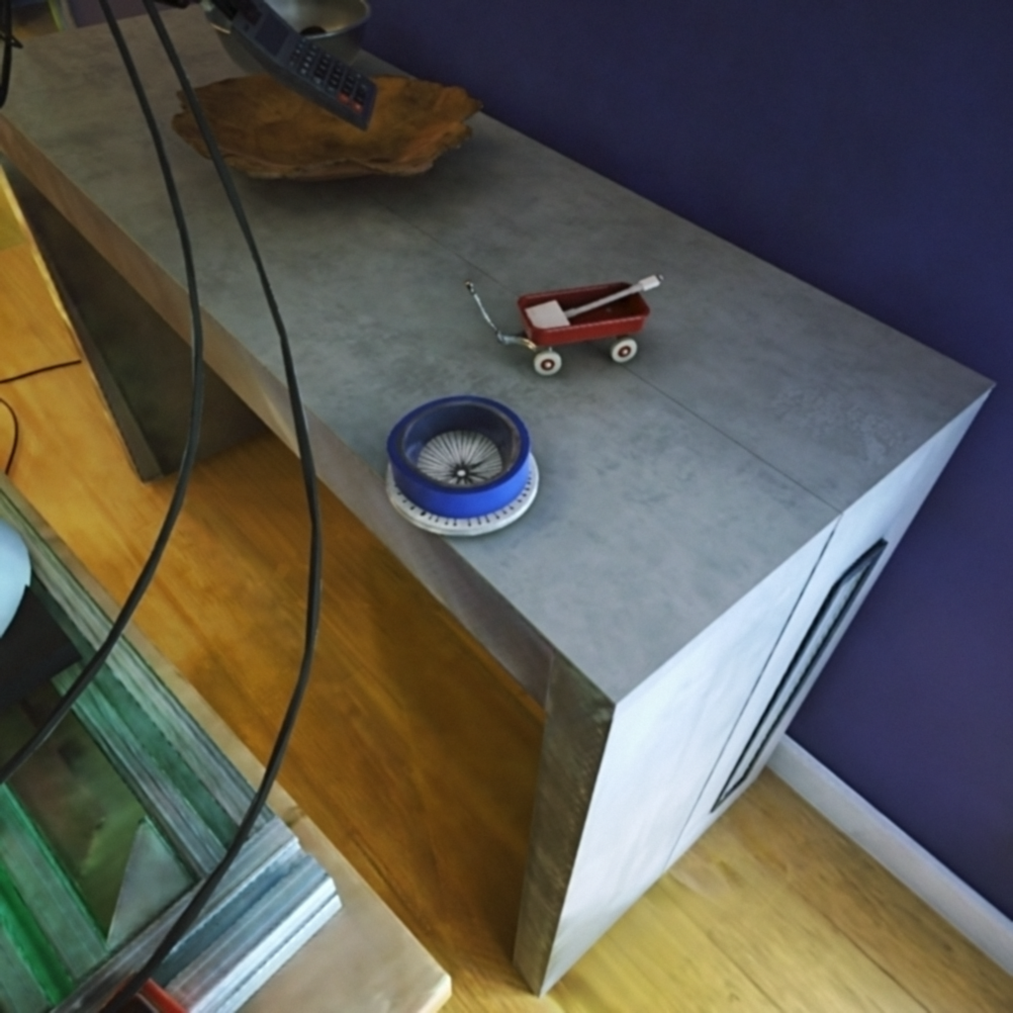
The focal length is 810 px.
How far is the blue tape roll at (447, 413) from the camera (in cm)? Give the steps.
Real span ≈ 9.4 cm
Edge pixels: (391, 471), (530, 443)
Apparent span = √((530 - 391)² + (471 - 443)²) = 142 px
Distance from the camera = focal length × real span / apparent span = 810 × 9.4 / 142 = 53.6 cm
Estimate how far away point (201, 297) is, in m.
0.70
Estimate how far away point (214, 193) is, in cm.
82.0
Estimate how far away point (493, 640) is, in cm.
54.6
